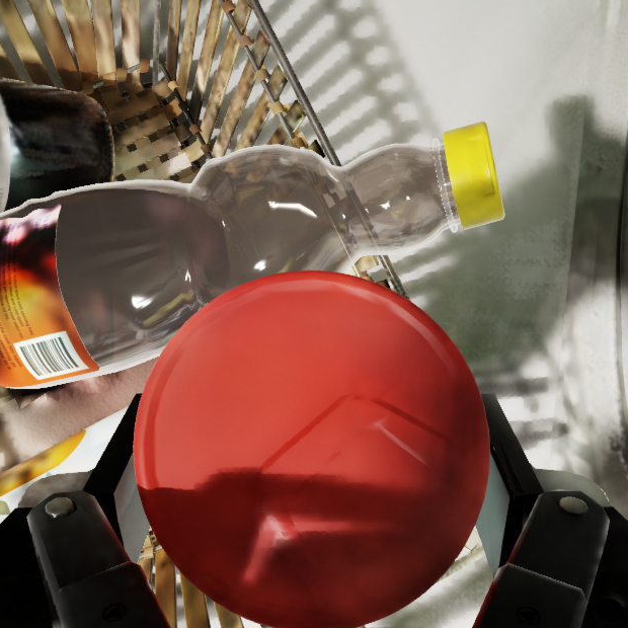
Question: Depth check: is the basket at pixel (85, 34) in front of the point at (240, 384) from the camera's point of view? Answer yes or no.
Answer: no

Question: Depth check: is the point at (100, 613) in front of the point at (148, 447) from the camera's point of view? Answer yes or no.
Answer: yes

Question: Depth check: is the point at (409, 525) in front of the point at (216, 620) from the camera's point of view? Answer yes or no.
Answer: yes

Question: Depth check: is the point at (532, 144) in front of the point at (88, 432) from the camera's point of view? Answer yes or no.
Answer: no

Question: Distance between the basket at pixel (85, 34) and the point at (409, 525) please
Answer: approx. 31 cm

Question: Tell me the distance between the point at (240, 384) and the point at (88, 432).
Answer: approx. 22 cm

